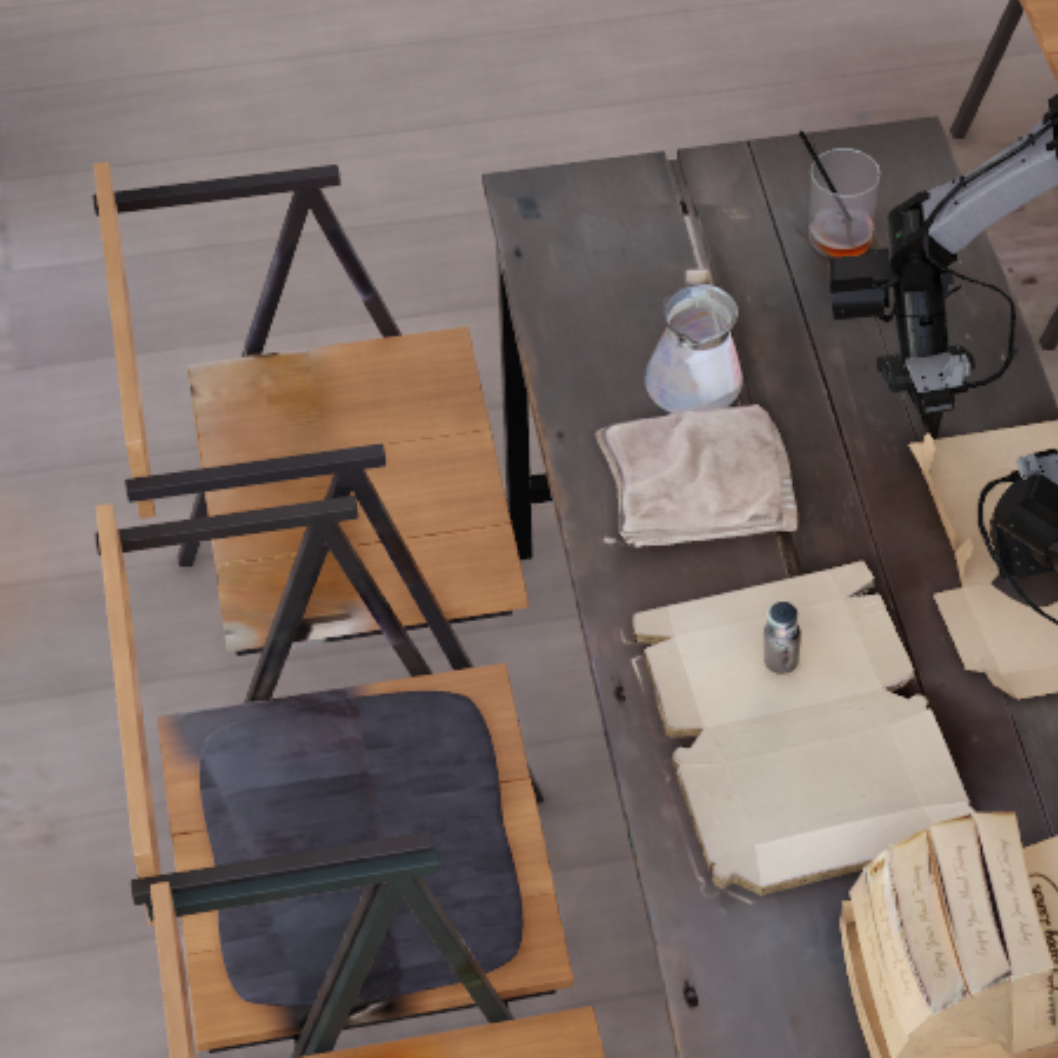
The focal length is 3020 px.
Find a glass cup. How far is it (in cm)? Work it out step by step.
Pixel: (847, 231)
Endpoints: (811, 201), (876, 205)
Apparent span = √((876 − 811)² + (205 − 201)²) = 65 px
Real span ≈ 8.0 cm
Distance = focal length × real span ÷ apparent span = 3020 × 8.0 ÷ 65 = 371.7 cm
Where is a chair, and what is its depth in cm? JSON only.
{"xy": [567, 1042], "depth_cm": 322.2}
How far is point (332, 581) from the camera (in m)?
3.616
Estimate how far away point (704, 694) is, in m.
3.208
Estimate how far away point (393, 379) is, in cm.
382.9
